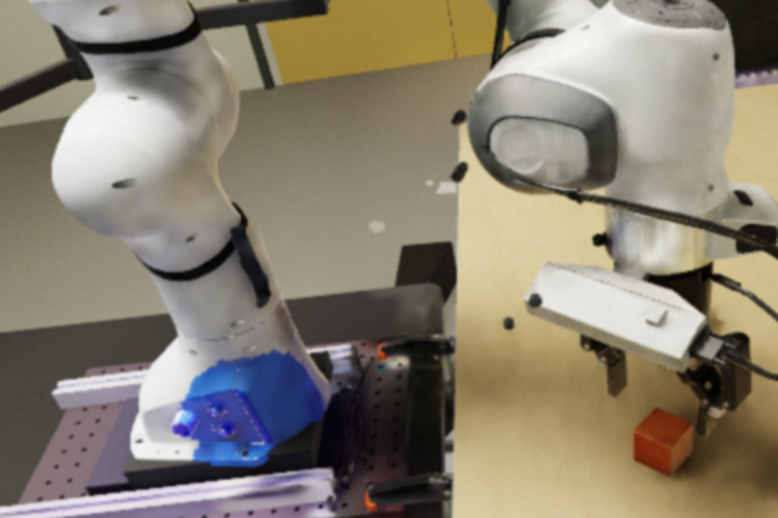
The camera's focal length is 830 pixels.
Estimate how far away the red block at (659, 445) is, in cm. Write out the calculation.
True size: about 5.4 cm
Endpoints: (649, 467), (675, 414)
Apparent size = sqrt((675 - 649)^2 + (467 - 414)^2) = 59 px
Distance = focal length * true size / apparent size = 830 * 5.4 / 59 = 76.0 cm
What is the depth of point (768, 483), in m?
0.729
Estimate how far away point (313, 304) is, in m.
1.198
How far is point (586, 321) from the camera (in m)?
0.577
